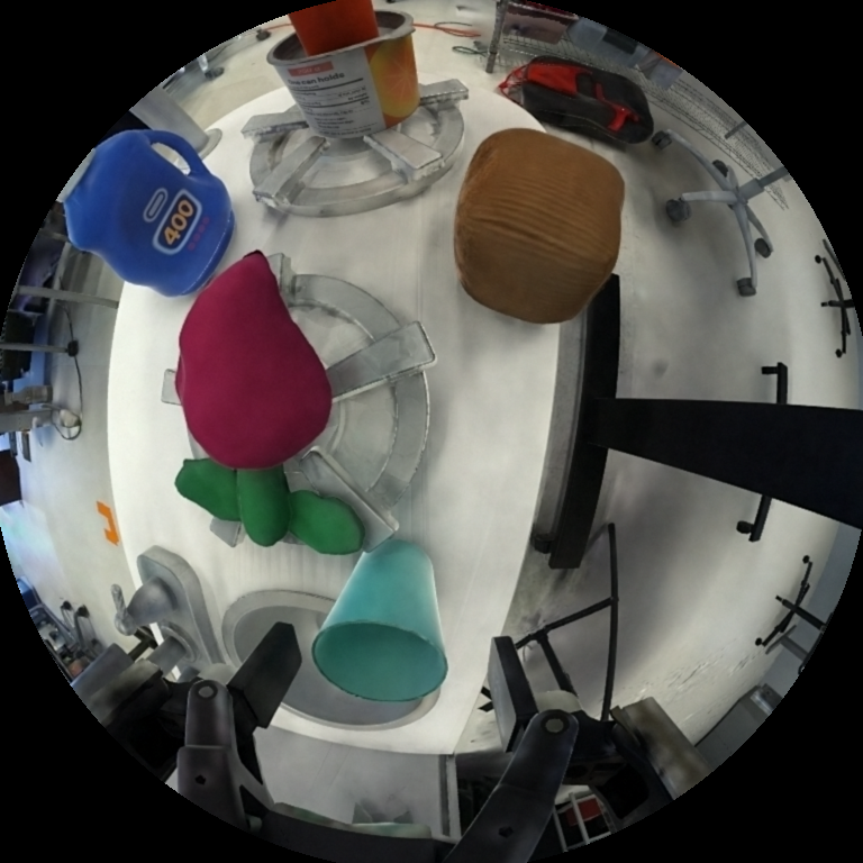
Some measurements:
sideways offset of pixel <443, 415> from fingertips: right 1.9 cm
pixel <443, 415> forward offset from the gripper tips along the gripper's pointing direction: 4.8 cm
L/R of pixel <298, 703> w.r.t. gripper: left
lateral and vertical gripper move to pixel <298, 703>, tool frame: left 10.0 cm; down 15.7 cm
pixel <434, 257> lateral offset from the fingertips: right 1.5 cm
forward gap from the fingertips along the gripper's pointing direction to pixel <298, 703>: 7.0 cm
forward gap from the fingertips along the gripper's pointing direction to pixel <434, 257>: 4.2 cm
